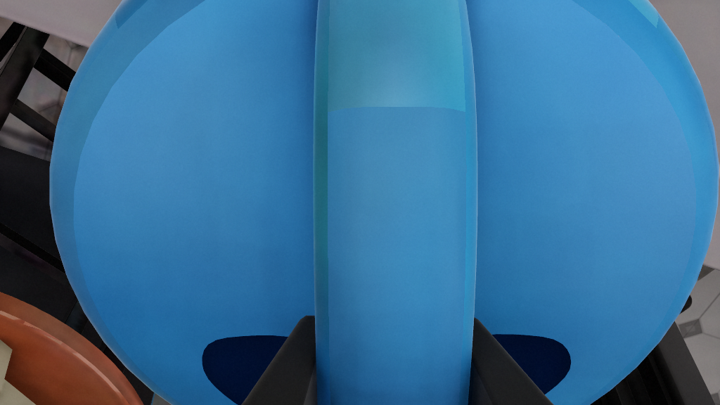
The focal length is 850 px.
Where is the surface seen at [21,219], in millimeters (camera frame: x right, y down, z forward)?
(-455, 23, 1145)

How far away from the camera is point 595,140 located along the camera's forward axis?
0.147 metres

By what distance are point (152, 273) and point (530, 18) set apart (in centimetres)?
8.3

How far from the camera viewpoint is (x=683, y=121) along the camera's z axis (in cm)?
15.0

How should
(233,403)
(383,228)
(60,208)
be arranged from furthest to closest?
1. (233,403)
2. (60,208)
3. (383,228)

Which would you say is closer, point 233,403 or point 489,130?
point 489,130

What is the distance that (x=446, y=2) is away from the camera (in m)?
0.112

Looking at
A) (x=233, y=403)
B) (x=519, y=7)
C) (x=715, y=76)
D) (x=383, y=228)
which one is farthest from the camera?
(x=715, y=76)

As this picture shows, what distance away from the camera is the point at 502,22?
13.7 cm

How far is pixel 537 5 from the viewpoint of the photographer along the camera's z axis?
137mm

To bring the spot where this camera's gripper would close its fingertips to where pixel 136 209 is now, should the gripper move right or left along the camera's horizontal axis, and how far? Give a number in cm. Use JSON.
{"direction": "left", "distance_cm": 4.5}

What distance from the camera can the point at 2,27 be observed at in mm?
1152

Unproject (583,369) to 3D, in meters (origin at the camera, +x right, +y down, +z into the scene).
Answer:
(0.047, 0.035, 0.178)

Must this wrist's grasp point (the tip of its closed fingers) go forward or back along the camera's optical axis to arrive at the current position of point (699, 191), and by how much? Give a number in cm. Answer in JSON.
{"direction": "forward", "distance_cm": 2.0}

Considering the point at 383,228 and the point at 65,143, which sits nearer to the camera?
the point at 383,228

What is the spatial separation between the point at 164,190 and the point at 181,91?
0.063ft

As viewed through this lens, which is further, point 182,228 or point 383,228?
point 182,228

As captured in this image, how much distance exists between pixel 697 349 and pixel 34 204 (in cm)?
112.0

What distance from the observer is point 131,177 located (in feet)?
0.500

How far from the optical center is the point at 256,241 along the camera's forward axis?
0.504 feet

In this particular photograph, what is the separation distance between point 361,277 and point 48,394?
0.502 metres

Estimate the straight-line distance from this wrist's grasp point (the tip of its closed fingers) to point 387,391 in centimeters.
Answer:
2.8

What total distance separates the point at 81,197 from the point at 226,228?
28 millimetres

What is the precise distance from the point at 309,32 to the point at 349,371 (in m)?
0.057

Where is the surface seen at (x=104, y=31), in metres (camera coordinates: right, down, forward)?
(-0.044, -0.029, 0.147)

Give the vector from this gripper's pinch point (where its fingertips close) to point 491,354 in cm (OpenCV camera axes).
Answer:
(1.3, -0.2, -2.1)

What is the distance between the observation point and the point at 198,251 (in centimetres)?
15.7
